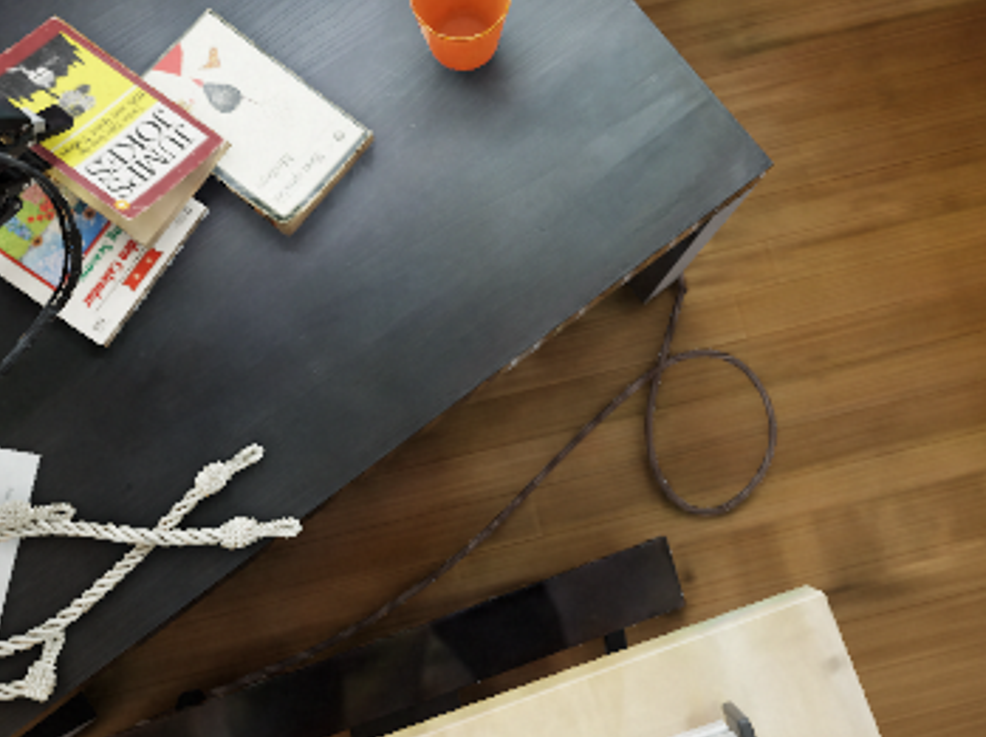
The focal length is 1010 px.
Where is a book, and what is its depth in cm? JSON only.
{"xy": [272, 151], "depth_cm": 80.5}
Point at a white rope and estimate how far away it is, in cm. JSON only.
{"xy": [43, 667], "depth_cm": 72.8}
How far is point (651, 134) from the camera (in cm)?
82.0
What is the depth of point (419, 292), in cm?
79.6
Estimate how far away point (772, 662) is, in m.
0.467
